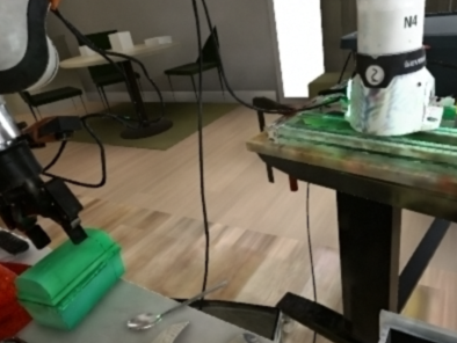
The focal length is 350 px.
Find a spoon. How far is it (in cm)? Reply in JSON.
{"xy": [144, 322], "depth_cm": 52.5}
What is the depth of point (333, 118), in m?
0.782
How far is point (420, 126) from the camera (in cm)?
62.8
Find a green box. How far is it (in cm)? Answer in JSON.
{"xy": [50, 291], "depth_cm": 49.8}
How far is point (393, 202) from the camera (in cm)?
64.5
